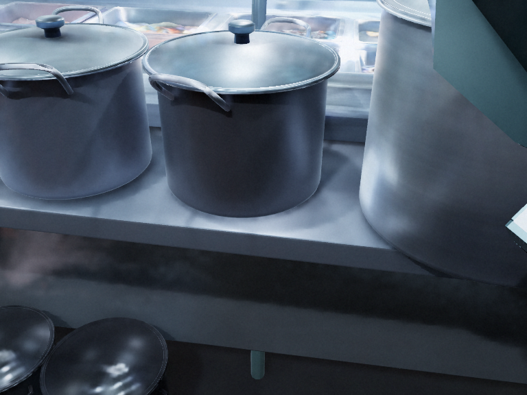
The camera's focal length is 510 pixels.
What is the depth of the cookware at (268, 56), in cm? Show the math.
Real size ≈ 28.1 cm
Endpoints: (143, 56), (339, 56)
Size in pixels = 339 - 143 = 196 px
Distance from the camera = focal length · real size / size in pixels = 510 · 28.1 / 196 = 73.1 cm
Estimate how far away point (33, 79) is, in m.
0.659
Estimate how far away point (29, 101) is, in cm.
68.9
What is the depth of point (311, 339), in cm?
128.5
